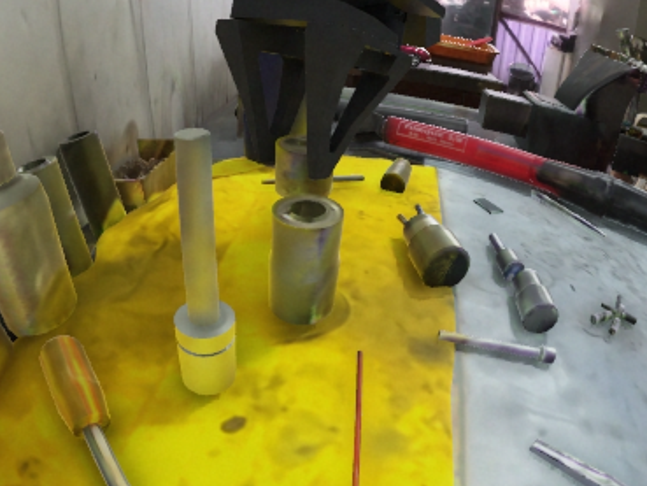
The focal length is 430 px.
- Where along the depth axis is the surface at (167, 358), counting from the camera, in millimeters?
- 174 mm
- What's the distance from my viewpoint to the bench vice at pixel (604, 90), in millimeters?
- 365 mm
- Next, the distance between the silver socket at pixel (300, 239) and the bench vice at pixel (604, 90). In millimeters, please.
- 395 mm
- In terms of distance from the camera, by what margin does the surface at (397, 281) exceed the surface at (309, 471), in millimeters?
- 95 mm
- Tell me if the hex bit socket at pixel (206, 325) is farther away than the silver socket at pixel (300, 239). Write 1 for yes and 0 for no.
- 0
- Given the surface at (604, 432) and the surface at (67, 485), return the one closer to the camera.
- The surface at (67, 485)
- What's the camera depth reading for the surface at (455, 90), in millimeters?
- 1082 mm
